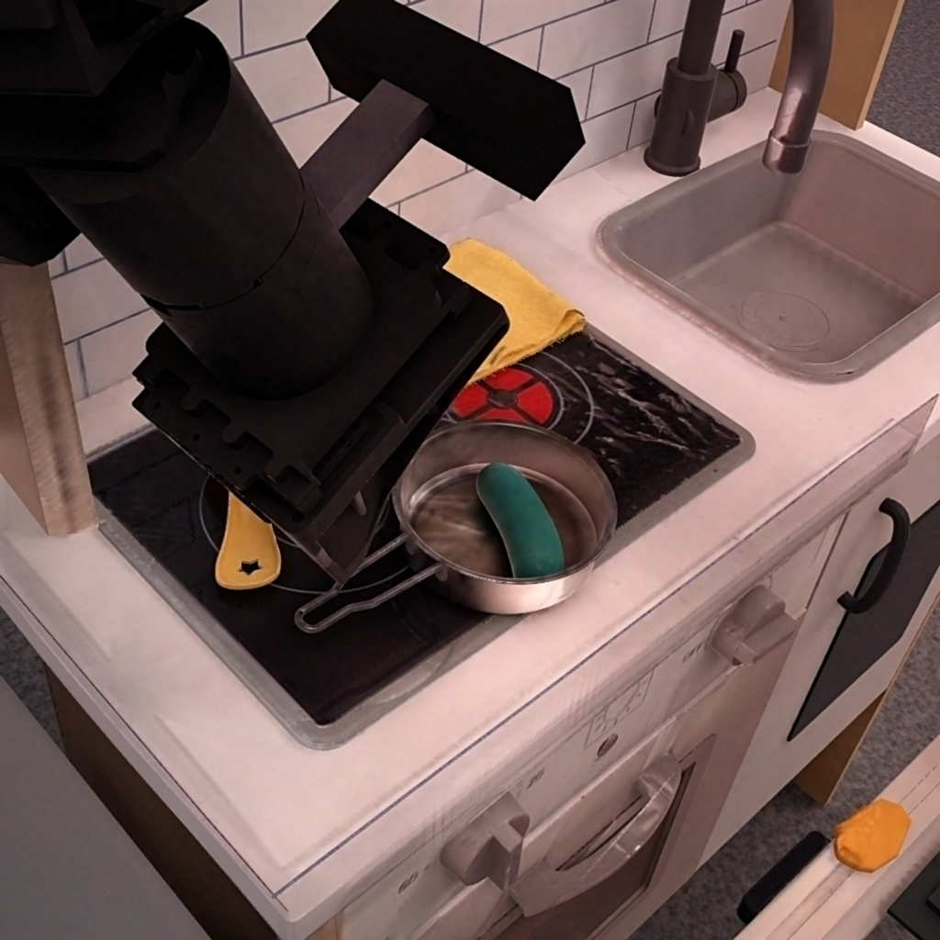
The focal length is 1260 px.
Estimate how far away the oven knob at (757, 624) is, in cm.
62.2
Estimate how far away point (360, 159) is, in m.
0.374
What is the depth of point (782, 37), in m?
0.877
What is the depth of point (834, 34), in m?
0.846
